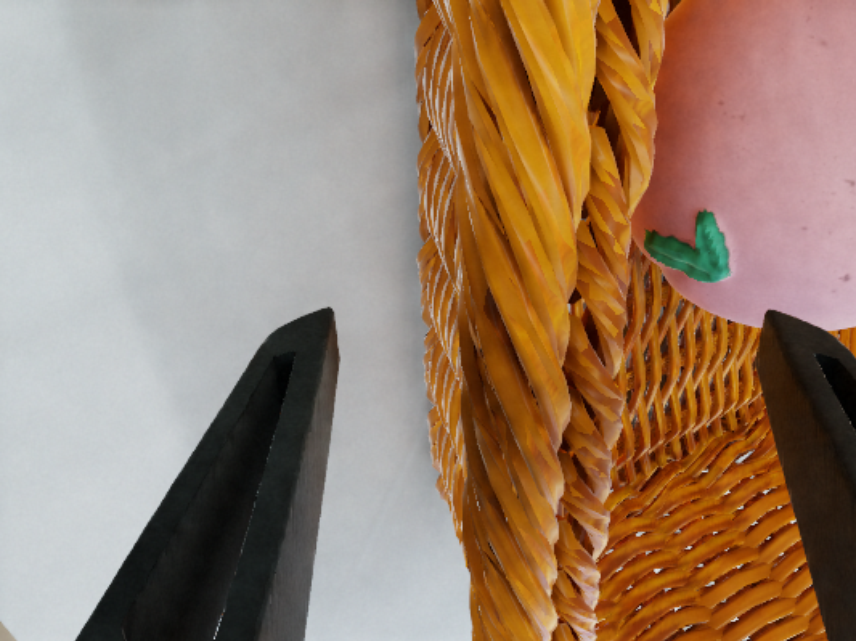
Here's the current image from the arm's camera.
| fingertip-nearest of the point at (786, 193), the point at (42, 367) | the point at (786, 193) |
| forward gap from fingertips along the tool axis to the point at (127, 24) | 3.9cm |
